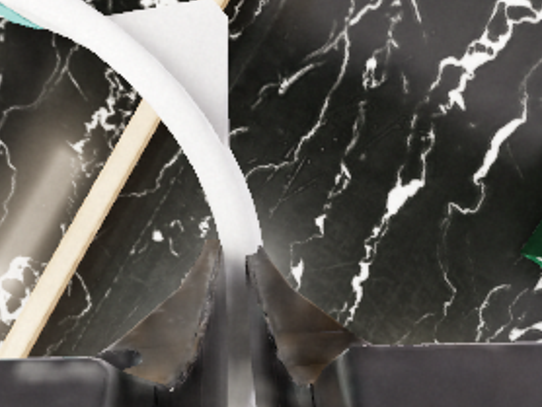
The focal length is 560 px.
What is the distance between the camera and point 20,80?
346 millimetres

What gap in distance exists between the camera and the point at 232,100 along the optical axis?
1.159 ft

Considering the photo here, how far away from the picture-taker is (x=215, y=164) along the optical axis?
0.136 m

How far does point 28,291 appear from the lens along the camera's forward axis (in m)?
0.347

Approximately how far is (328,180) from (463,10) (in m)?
0.136

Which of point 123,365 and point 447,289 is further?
point 447,289

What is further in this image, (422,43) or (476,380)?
(422,43)

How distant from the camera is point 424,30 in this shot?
14.16 inches

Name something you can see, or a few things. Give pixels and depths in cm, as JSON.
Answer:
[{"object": "wooden rack", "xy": [36, 312], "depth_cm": 30.2}]

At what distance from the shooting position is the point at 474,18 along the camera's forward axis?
1.185 ft

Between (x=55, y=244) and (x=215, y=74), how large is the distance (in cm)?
24.3

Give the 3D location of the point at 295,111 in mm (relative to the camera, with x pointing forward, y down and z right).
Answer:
(355, -58, 15)

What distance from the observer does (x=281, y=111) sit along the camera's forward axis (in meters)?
0.355

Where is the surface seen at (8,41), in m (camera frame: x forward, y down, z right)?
(0.345, -0.105, -0.170)

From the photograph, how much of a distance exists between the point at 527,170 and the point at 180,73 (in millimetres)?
286

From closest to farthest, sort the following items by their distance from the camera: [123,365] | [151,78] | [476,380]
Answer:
[476,380], [123,365], [151,78]

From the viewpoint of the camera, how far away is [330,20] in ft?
1.169

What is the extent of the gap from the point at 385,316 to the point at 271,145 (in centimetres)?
12.9
